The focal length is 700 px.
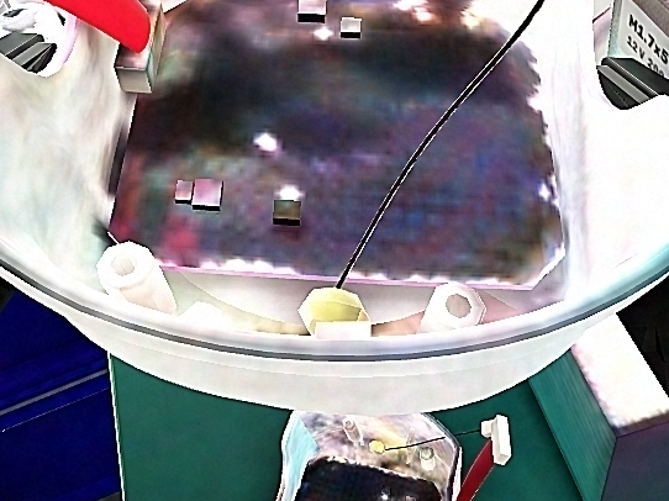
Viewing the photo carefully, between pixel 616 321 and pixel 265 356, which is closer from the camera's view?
pixel 265 356

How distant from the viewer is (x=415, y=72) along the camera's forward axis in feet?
0.326

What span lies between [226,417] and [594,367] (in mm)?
175

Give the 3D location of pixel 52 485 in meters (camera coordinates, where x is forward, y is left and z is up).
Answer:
(1.099, 0.428, -0.355)

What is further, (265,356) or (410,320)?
(410,320)

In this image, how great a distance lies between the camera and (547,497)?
280mm

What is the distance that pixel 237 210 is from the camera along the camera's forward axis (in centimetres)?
8.7

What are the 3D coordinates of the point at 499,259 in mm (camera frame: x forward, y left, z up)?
(85, -20, -1)

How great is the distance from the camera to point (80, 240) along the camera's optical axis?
0.290ft

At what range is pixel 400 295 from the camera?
3.70 inches

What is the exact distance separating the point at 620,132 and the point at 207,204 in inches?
1.87

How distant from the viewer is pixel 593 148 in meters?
0.080

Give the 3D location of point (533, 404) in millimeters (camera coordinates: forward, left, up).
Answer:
(303, -84, -64)

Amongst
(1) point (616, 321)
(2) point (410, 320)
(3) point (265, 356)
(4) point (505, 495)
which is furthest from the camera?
(4) point (505, 495)

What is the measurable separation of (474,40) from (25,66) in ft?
0.202

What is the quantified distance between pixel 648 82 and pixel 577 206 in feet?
0.053

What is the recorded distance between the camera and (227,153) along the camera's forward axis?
9.1cm

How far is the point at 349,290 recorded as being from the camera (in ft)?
0.308

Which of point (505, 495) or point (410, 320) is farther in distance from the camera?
point (505, 495)

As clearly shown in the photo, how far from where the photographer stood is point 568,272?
0.087m

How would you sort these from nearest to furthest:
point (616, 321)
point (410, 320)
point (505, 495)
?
1. point (410, 320)
2. point (616, 321)
3. point (505, 495)

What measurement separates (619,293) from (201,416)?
0.298 m

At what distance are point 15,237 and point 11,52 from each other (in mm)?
23
